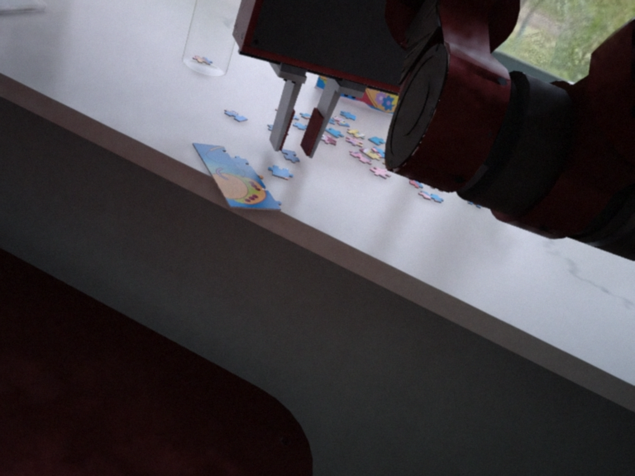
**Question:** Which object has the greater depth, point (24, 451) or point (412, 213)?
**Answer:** Point (412, 213)

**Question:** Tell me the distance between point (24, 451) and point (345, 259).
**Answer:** Roughly 26.8 centimeters

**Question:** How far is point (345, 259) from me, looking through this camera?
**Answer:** Roughly 49.3 centimeters

